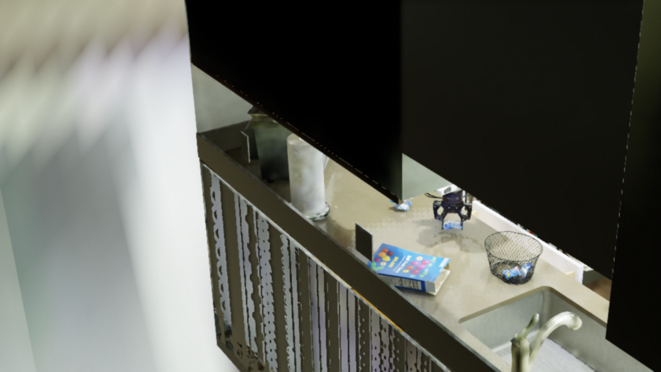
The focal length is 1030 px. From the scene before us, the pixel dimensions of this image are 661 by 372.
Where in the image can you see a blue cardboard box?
[420,268]

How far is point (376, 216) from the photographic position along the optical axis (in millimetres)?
3885

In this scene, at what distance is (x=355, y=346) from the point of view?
360.0cm

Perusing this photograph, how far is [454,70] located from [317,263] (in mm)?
1243

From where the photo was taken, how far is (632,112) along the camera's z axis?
2.151 m

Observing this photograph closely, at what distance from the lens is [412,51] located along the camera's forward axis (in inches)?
110.24

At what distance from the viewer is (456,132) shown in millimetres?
2721

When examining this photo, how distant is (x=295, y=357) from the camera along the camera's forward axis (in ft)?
13.368

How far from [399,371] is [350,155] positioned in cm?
72.6

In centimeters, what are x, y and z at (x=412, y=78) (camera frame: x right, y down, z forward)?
(22.7, -29.7, 283.1)

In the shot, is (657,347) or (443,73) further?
(443,73)

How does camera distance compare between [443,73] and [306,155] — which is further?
[306,155]

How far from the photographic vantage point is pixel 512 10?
7.862 ft

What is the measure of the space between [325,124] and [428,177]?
1.467 feet

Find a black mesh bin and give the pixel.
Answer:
(494, 271)

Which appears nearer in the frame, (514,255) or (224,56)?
(514,255)

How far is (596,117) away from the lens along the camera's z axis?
2247 mm

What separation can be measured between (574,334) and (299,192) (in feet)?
3.678

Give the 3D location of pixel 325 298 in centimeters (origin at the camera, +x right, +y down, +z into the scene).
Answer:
(-1.7, 40.5, 368.9)
